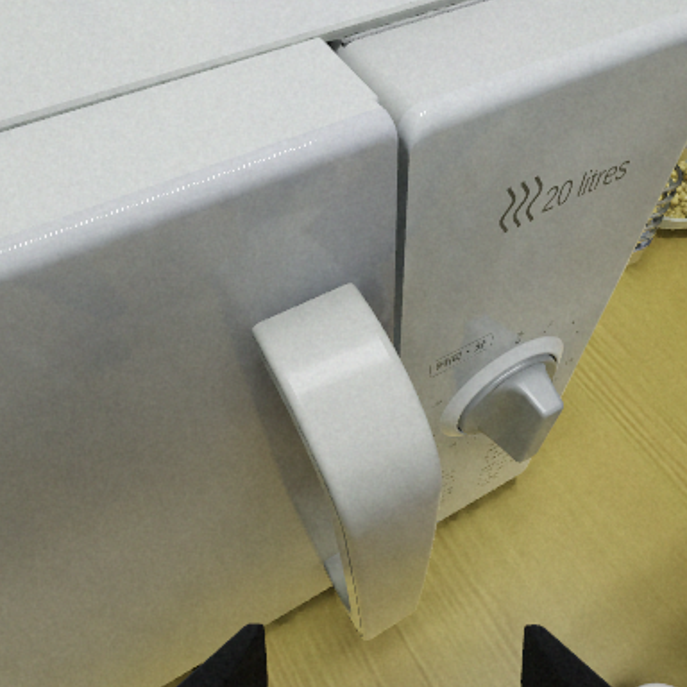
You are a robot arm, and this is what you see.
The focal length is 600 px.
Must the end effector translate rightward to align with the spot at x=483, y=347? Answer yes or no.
yes

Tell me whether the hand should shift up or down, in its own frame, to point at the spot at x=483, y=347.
up

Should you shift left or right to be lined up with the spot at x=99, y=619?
left

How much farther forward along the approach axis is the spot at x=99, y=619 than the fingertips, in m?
0.054m

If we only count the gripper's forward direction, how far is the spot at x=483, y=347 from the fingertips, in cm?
7.6cm

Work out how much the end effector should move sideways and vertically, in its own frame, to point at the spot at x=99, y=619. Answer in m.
left: 0.082m, down: 0.040m

